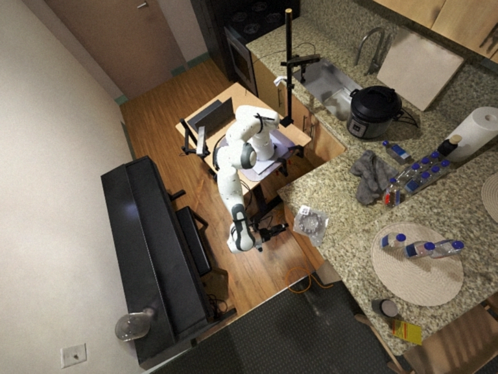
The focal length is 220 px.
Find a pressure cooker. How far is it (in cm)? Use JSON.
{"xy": [362, 123], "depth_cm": 132.5}
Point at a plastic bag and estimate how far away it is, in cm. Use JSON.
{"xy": [312, 224], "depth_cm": 126.1}
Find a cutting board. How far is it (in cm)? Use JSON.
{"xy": [423, 66], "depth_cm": 134.4}
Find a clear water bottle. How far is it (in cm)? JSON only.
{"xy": [409, 252], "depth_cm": 97.3}
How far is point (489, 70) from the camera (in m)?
1.114
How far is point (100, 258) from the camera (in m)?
1.355
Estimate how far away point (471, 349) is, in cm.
106.5
